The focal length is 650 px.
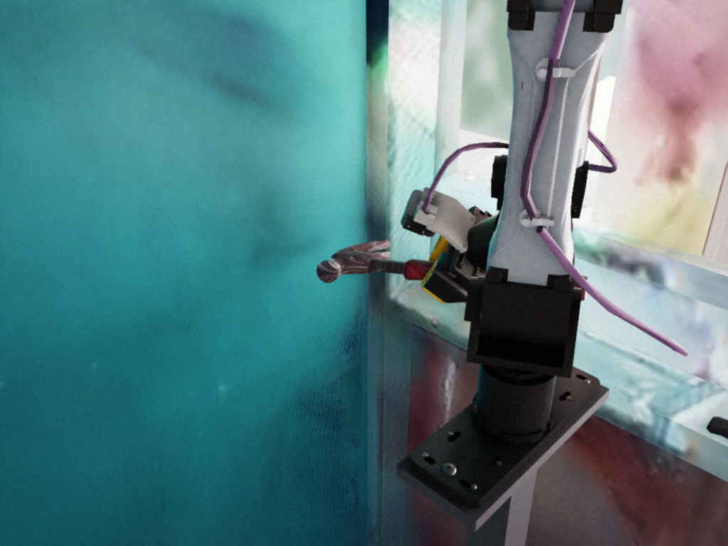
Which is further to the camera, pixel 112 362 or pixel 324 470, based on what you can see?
pixel 324 470

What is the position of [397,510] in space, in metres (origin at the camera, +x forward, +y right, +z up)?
(1.362, 0.071, -0.500)

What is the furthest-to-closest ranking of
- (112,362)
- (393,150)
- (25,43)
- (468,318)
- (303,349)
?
(303,349) > (393,150) > (112,362) > (25,43) > (468,318)

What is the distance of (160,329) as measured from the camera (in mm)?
794

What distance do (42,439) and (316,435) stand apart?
49.4 cm

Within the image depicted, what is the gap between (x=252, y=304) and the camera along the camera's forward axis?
89.7 cm

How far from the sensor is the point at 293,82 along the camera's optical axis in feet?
2.685

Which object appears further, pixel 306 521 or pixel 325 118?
pixel 306 521

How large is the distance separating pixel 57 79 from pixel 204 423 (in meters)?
0.499

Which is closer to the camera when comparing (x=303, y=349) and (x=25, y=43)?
(x=25, y=43)

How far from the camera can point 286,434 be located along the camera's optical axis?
105.5cm

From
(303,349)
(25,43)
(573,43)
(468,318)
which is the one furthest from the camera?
(303,349)

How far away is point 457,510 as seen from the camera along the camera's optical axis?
1.610 ft

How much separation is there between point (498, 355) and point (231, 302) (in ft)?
1.480

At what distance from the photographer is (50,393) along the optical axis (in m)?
0.712

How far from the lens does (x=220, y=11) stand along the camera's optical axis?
0.708 metres

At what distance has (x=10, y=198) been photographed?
0.612m

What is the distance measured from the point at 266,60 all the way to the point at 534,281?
461 mm

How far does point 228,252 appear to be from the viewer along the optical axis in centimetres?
83.3

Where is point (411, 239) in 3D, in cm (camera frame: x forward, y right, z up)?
(105.8, 7.9, 5.5)

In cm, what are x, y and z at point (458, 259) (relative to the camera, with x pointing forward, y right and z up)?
(71.3, 10.5, 1.5)

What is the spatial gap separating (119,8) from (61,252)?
0.823ft

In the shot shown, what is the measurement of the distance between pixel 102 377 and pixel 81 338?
2.46 inches
